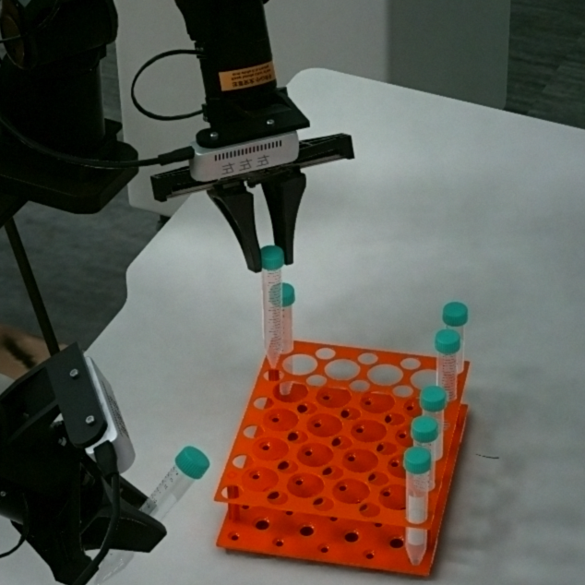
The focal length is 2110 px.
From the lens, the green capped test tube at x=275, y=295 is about 170 centimeters away.
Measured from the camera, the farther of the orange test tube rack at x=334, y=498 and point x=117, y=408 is the orange test tube rack at x=334, y=498.
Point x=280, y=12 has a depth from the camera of 289 centimeters.
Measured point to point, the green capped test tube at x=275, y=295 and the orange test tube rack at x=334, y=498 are 18 centimeters apart.
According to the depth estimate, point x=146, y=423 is 180 centimeters from the camera.
